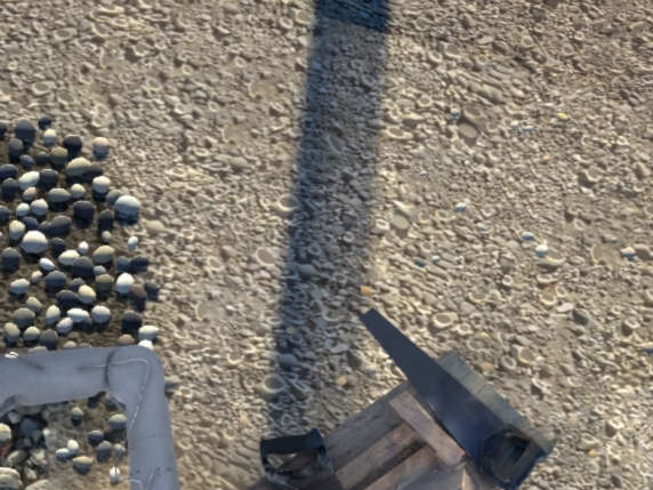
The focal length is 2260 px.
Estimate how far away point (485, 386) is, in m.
4.73
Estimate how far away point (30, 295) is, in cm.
573.3
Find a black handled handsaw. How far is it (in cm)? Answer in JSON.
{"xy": [418, 366], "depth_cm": 475.1}
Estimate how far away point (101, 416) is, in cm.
554.9
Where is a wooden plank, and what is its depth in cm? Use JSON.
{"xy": [430, 431], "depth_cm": 463.4}
